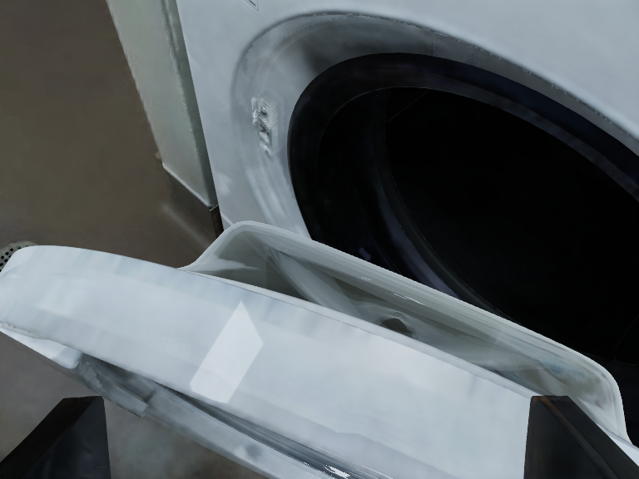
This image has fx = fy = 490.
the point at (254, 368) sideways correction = 2 cm left.
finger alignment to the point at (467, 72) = 8 cm right / 10 cm up.
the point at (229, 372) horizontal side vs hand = Left.
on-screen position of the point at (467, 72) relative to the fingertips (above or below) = Above.
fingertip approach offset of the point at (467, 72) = 18 cm.
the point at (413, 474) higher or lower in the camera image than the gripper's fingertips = Lower.
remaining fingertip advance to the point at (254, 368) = 5 cm.
